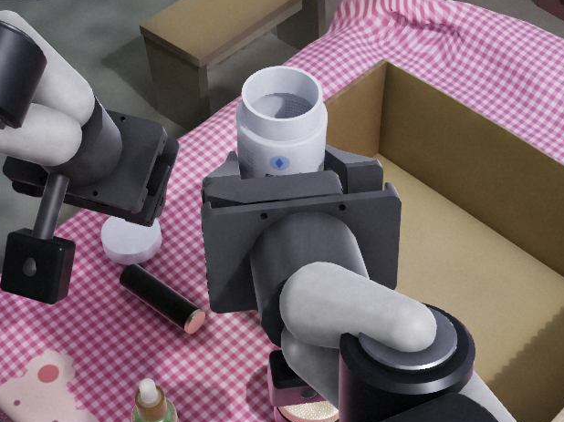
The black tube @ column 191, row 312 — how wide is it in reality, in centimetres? 2.0 cm
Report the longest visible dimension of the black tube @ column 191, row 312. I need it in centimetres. 2.8 cm
